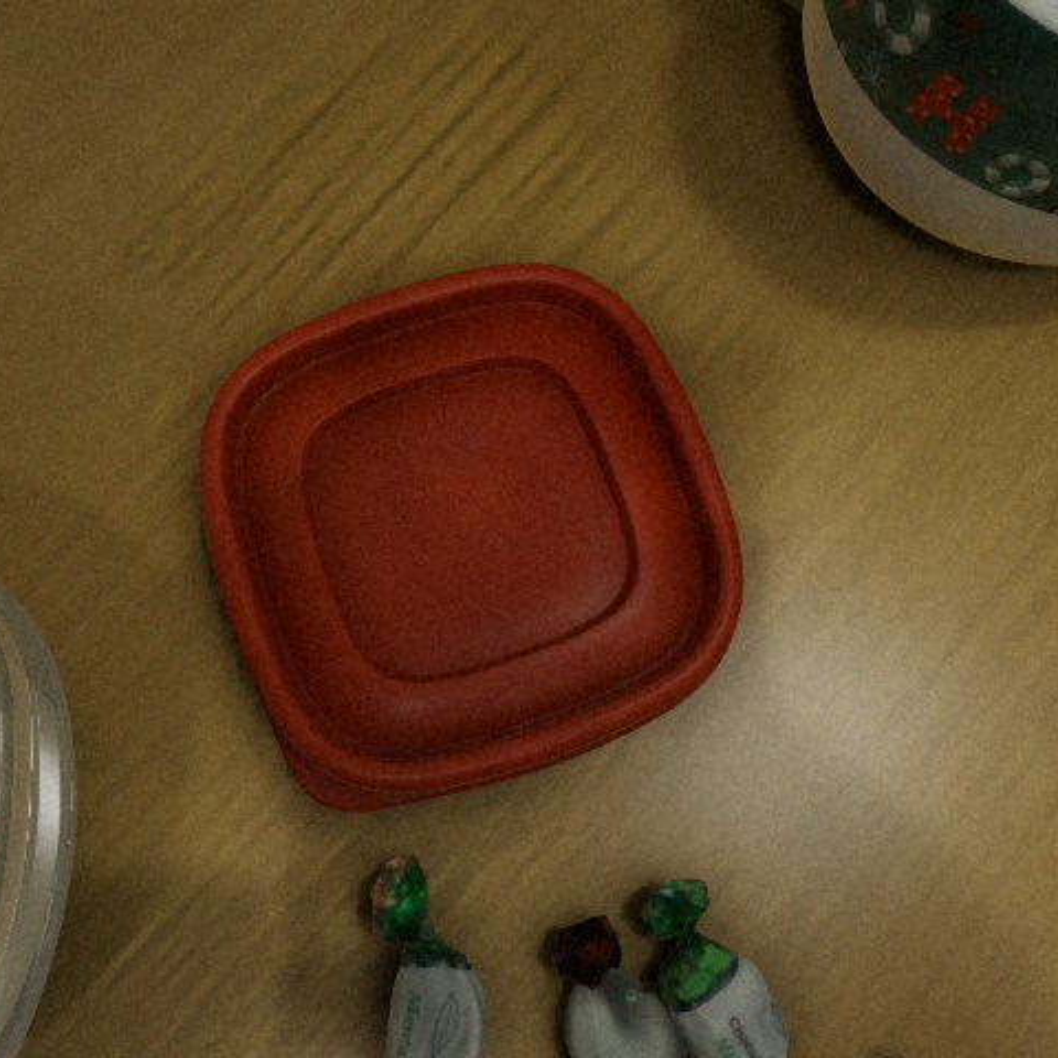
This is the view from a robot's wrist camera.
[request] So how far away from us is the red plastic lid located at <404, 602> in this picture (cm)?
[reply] 24.7
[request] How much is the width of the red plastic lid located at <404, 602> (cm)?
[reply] 11.1
